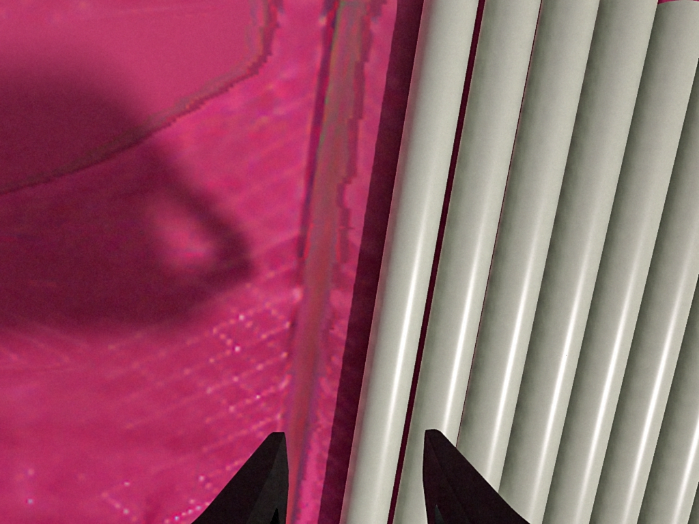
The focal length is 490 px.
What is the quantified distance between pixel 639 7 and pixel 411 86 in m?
0.07

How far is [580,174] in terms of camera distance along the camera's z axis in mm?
161

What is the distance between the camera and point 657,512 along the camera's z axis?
0.577 feet

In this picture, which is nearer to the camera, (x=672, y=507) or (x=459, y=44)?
(x=459, y=44)

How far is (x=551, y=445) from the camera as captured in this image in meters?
0.17

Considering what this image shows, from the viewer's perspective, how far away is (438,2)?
0.498 feet

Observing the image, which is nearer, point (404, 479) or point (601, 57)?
point (601, 57)

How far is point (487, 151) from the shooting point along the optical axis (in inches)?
6.19

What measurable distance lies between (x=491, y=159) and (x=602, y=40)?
0.171 ft

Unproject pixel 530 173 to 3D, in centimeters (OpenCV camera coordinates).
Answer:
(5.9, -2.9, 15.9)

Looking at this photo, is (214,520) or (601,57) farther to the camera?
(601,57)

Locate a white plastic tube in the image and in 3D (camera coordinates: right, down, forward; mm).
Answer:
(439,73), at (28, -60, 153)

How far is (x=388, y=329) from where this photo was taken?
165 millimetres

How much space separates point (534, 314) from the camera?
168mm

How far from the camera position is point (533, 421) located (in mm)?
171

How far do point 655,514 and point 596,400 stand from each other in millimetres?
51

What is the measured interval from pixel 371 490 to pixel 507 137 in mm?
130

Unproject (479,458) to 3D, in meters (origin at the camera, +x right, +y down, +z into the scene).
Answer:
(0.046, 0.069, 0.171)
